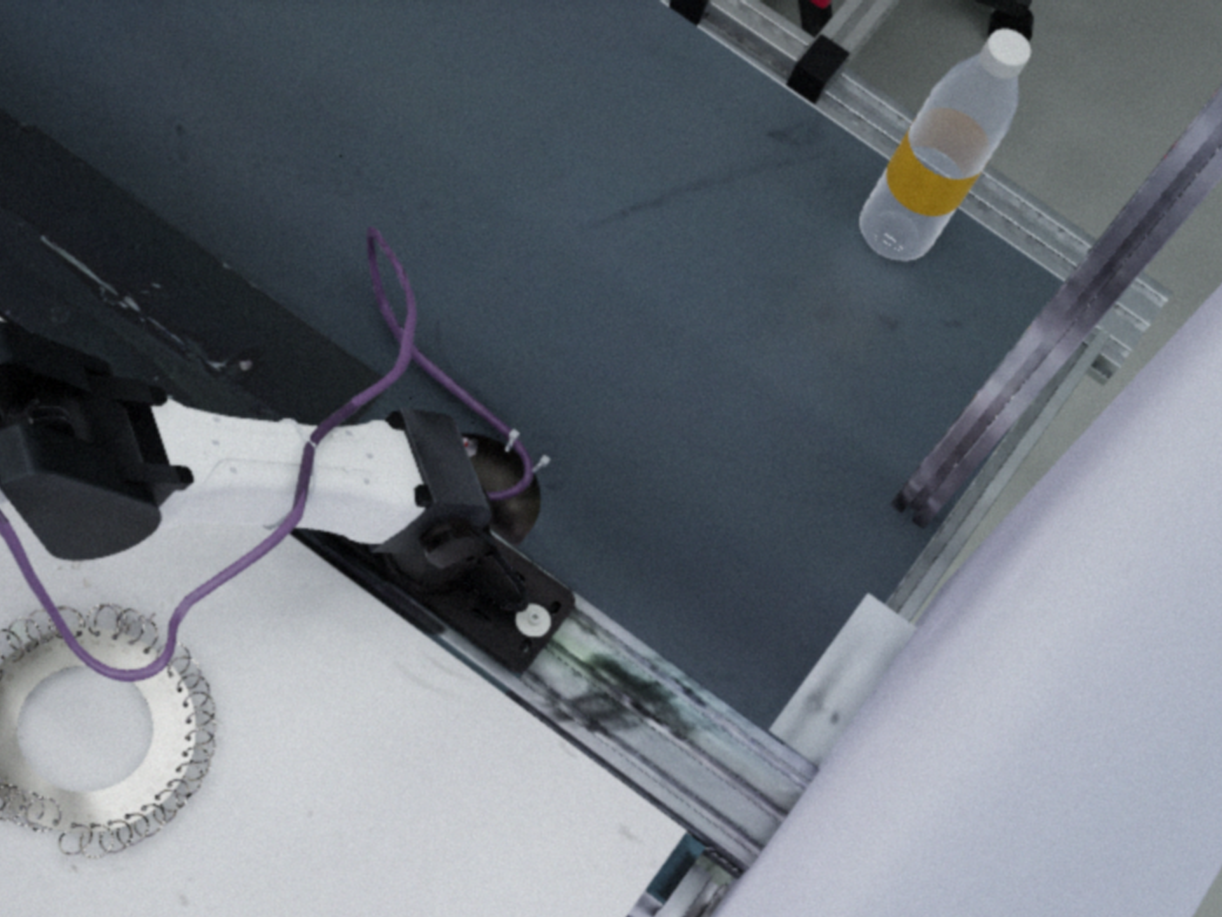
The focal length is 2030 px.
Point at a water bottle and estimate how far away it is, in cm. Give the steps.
Location: (923, 159)
Opposite edges: (913, 121), (984, 165)
Apparent span = sqrt((984 - 913)**2 + (165 - 121)**2) = 84 px
True span ~ 5.9 cm
Distance from the camera = focal length * true span / apparent span = 2030 * 5.9 / 84 = 142.6 cm
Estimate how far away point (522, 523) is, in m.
1.485
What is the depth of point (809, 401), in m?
1.482
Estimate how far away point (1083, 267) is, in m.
1.172
